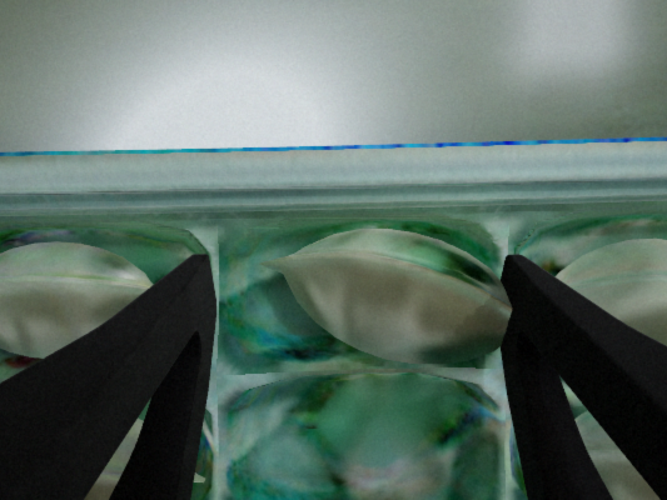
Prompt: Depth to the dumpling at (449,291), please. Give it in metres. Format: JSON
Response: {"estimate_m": 0.112}

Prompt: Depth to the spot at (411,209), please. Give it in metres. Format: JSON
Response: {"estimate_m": 0.129}

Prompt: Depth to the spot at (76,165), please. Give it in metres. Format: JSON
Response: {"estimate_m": 0.114}

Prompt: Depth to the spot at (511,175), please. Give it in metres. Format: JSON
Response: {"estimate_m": 0.113}

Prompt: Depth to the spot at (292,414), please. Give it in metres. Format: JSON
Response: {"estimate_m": 0.147}

